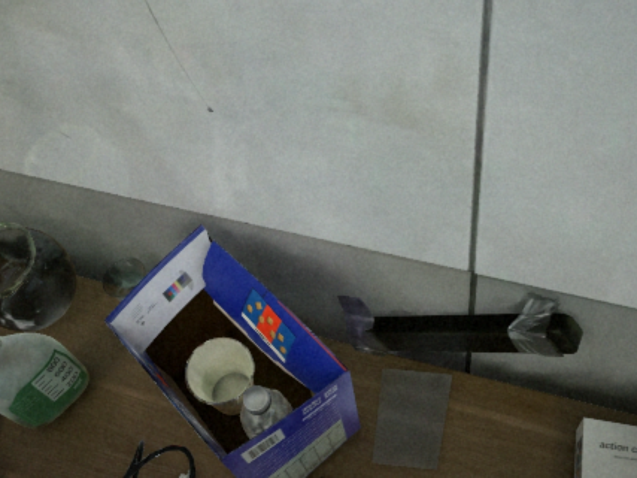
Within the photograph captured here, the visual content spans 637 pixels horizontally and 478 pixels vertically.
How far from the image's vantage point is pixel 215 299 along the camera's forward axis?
2.819ft

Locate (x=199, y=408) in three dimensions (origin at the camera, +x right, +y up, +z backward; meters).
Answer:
(-0.169, -0.240, -0.963)

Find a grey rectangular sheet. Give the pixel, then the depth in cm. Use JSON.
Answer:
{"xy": [410, 395], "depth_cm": 92.5}

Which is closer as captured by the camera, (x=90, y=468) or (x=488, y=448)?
(x=488, y=448)

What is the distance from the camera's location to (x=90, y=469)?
3.106 feet

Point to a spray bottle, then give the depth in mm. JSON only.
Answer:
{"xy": [21, 371], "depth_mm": 884}

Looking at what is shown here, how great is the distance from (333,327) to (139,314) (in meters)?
0.339

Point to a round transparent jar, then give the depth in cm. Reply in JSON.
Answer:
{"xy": [9, 268], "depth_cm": 111.3}

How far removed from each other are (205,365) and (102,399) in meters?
0.195

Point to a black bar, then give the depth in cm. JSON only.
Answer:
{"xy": [379, 339], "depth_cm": 93.2}

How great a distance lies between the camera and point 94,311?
1.077 metres

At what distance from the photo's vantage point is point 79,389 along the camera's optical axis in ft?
3.247

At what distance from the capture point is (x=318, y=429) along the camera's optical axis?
798 millimetres

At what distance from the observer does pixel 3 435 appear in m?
0.995

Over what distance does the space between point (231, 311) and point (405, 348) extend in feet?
0.811

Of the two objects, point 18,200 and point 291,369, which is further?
point 18,200

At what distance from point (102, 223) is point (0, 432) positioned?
0.342 meters

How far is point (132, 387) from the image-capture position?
100.0cm

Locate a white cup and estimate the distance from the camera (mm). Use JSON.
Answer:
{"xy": [230, 377], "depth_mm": 971}

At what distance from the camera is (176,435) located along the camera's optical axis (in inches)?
37.47

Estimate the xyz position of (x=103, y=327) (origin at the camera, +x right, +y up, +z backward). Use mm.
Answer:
(-335, -139, -1059)
